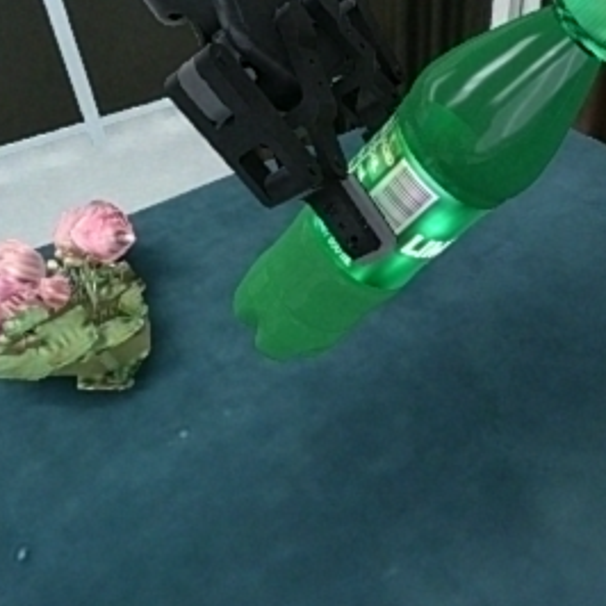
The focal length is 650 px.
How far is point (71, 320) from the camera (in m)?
0.441
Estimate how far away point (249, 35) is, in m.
0.236
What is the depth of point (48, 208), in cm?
199.8
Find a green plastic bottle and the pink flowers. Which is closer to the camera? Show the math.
Green plastic bottle: pixel (472, 92), depth ~ 23.6 cm
Pink flowers: pixel (62, 338), depth ~ 43.2 cm
Depths: 23.6 < 43.2
Answer: green plastic bottle
